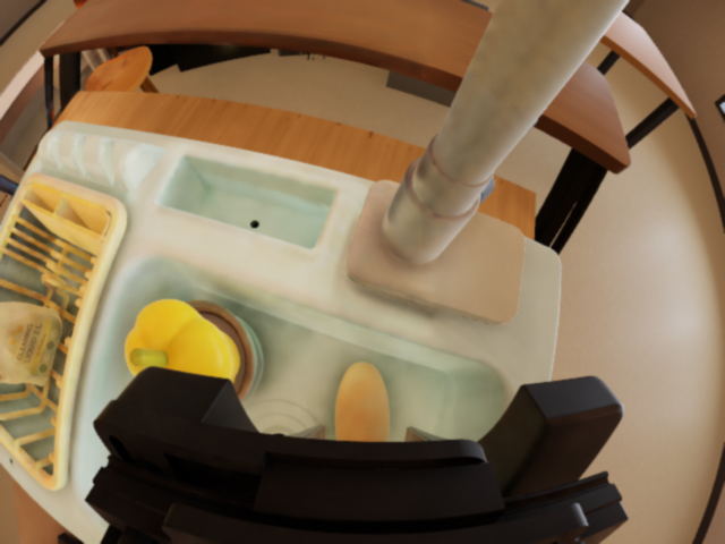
Depth check: is the orange-brown potato @ (356, 424) in front of the faucet @ (547, 36) from the camera's point of view?
A. No B. Yes
-> A.
Report the depth value at the point at (400, 372).
A. 12.7 cm B. 18.7 cm
-> B.
Which has more distance from the camera: the point at (281, 339) or the point at (383, 500)?
A. the point at (281, 339) B. the point at (383, 500)
-> A.
Please compute the straight-line distance between the faucet @ (547, 36) and the point at (194, 356).
A. 1.3 cm B. 13.6 cm C. 2.8 cm D. 6.2 cm
-> B.
is the point at (194, 356) more distant from the lens than the yellow dish rack @ (71, 211)
A. Yes B. No
-> B.
the point at (138, 249) or the point at (449, 143) nearer to camera
A. the point at (138, 249) B. the point at (449, 143)
-> B.
Roughly how far is the orange-brown potato @ (356, 424) from the point at (138, 249) in the actual scene?
A. 58.1 cm B. 29.0 cm C. 14.5 cm
-> C.
